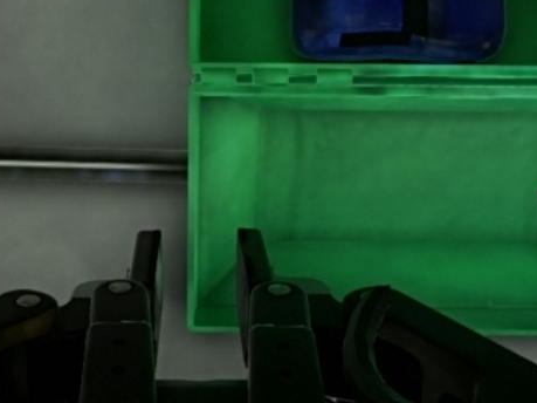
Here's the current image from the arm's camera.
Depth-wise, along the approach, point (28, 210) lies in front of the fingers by 4.3 cm.
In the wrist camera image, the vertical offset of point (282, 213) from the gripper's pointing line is 0.3 cm up.
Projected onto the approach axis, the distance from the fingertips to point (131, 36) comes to 7.3 cm.
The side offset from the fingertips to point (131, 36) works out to 2.3 cm left.
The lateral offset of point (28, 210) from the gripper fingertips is 5.4 cm left.
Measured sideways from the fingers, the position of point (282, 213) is 2.6 cm right.
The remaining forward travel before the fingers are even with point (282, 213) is 3.2 cm.
